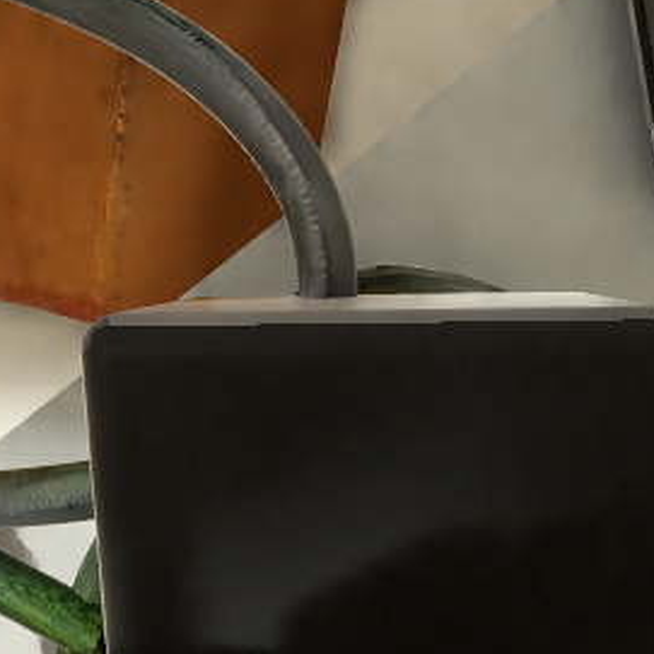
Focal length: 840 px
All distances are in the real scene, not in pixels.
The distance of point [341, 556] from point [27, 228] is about 21.5 cm.
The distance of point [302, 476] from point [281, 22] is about 20.6 cm.
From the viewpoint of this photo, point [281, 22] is 25.6 cm away.
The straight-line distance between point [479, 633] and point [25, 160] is 22.7 cm.
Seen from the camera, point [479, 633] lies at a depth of 8.2 cm.
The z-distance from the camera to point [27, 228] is 26.7 cm.
